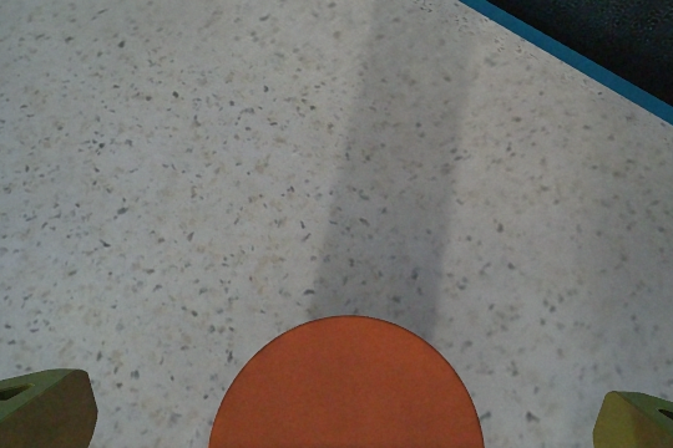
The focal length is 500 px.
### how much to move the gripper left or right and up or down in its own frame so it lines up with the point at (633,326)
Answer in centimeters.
12 right, 6 down

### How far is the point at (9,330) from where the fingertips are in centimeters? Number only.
18

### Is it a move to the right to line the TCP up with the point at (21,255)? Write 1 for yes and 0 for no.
0

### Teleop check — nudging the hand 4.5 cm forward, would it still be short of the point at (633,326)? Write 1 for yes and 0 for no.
1

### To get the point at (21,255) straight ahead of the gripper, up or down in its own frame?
down

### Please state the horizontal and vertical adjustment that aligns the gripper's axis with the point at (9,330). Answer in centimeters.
14 left, 6 down

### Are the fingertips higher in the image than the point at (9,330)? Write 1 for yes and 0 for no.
0

